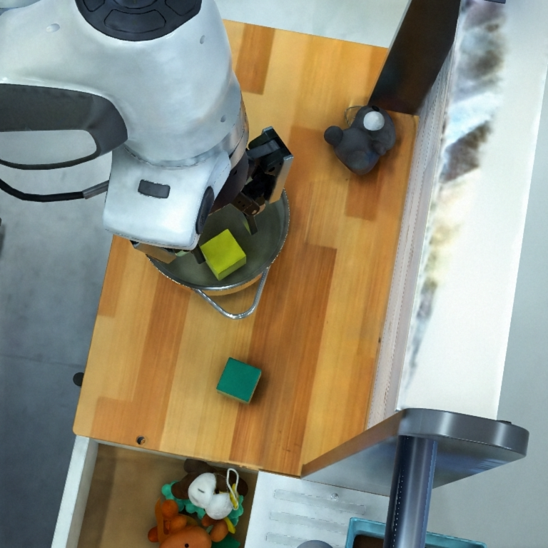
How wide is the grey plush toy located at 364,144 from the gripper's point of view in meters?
I'd estimate 0.059 m.
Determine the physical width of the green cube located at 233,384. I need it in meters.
About 0.030 m.
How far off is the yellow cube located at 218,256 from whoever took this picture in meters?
Depth: 1.043 m.
